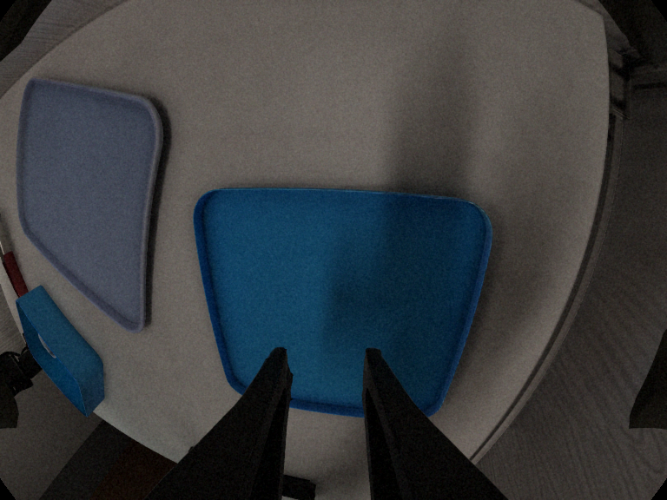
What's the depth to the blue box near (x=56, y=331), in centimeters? 24.9 centimeters, roughly.
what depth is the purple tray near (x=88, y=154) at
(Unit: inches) The camera is 6.8 inches from the purple tray near (x=88, y=154).
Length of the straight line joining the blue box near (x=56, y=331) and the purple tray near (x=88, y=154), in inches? 11.1 inches or so.
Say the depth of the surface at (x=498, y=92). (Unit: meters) That's 0.122 meters.
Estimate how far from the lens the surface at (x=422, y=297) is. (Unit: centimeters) Approximately 17.1 centimeters.
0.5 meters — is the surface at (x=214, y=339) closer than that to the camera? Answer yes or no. Yes.
